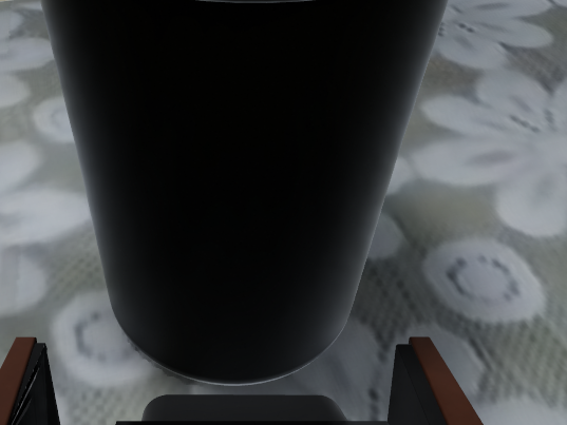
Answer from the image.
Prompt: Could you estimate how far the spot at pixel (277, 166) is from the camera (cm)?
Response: 13.5 cm.

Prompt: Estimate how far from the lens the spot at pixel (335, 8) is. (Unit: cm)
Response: 11.2 cm.

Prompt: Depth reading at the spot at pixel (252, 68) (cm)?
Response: 11.7 cm.

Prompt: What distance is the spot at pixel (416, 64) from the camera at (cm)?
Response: 13.8 cm.

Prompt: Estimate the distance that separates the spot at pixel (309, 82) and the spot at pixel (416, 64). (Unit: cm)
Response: 2.6 cm.

